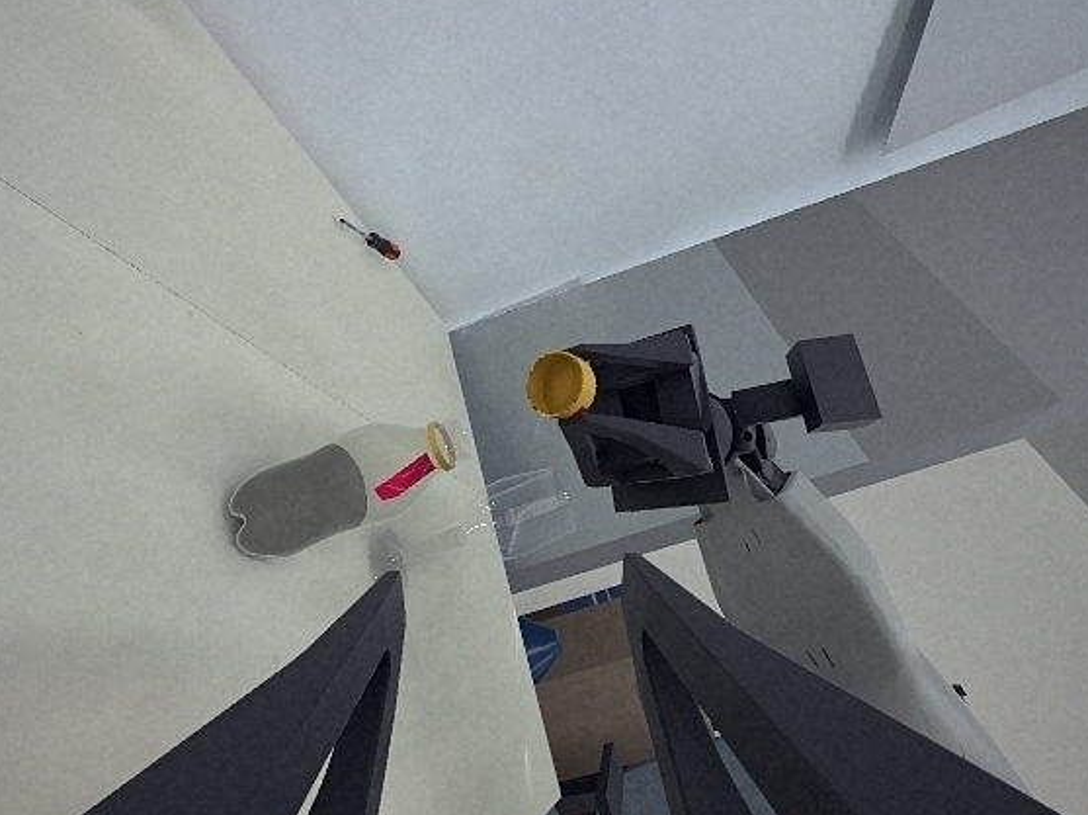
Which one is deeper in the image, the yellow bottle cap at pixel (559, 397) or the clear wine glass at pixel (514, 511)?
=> The clear wine glass
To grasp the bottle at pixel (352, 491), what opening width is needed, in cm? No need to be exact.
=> 6 cm
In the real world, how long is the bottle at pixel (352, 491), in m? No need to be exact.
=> 0.14 m
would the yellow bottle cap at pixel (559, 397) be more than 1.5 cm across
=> Yes
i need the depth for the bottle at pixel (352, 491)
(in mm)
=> 277 mm
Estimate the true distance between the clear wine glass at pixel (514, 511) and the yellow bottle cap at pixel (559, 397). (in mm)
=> 207 mm
